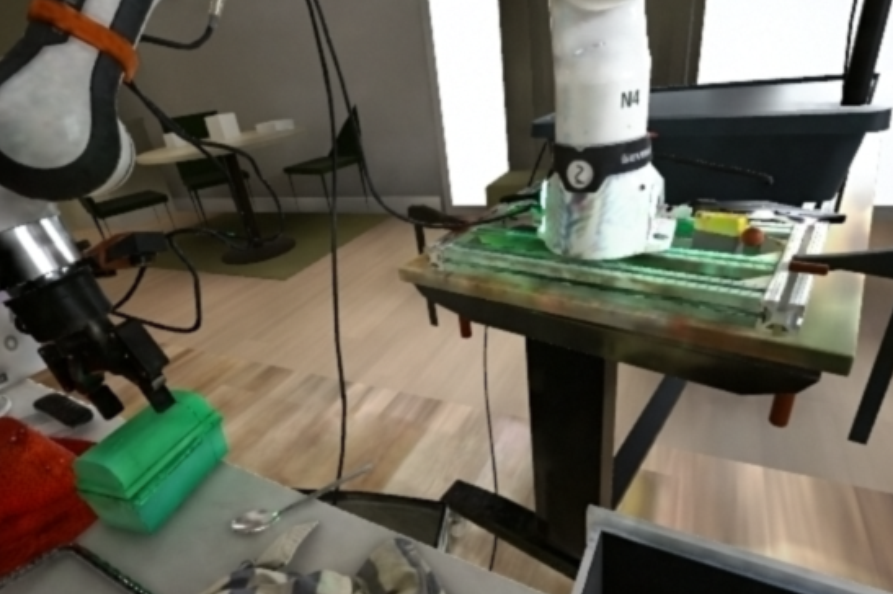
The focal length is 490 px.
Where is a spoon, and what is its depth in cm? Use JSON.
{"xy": [255, 523], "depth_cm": 52.5}
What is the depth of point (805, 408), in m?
1.402
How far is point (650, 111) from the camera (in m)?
0.883
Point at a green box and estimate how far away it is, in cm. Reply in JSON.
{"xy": [123, 478], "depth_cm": 49.8}
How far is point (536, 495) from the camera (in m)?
0.919
